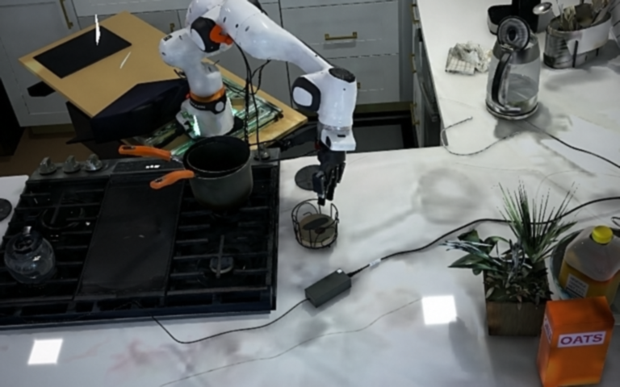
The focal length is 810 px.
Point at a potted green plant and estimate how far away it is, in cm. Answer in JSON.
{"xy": [525, 304], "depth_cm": 176.1}
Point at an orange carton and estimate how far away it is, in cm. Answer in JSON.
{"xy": [560, 347], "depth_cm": 165.9}
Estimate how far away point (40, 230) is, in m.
2.153
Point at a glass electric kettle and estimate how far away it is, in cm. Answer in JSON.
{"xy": [515, 88], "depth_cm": 239.2}
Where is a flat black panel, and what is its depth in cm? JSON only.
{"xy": [81, 45], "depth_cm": 339.1}
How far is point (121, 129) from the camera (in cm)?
279.7
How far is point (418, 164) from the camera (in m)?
2.348
